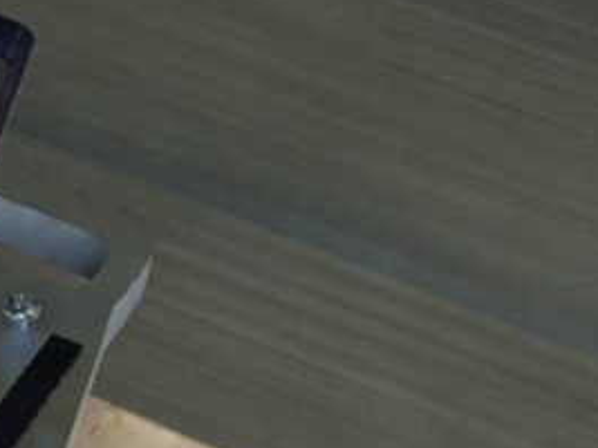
Guess how far the point at (570, 106) is from the lens. [meters] Roughly is fine. Return JSON. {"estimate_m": 2.3}
Give the depth of the point at (265, 256) relative to the camera. [meters] Roughly is fine. Return JSON. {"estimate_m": 1.9}
is the point at (52, 209) closer than 1.3 m to the camera
Return JSON. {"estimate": true}
Along the viewing direction, how far away is the point at (475, 395)? [meters] Roughly is fine. Return JSON. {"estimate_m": 1.8}
Measure the point at (475, 395) to the point at (81, 173), straight line. [meters] Roughly is fine. Return JSON. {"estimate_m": 0.5}
Give me the range from the camera to the point at (395, 14). [meters] Roughly is fine. Return JSON. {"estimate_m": 2.3}
Depth reading at the point at (81, 173)? [meters] Roughly is fine. Return JSON. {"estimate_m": 1.9}
